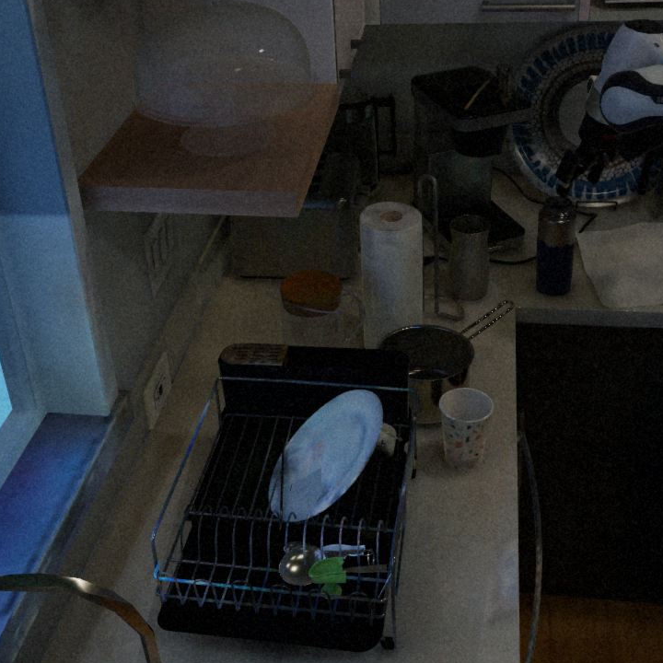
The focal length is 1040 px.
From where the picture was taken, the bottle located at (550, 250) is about 7ft away.
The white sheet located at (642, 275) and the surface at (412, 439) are 3ft apart.
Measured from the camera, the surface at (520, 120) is 7ft away.
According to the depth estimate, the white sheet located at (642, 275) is 7ft from the camera.
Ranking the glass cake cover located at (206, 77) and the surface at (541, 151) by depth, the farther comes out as the surface at (541, 151).
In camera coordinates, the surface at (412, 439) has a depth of 5ft.
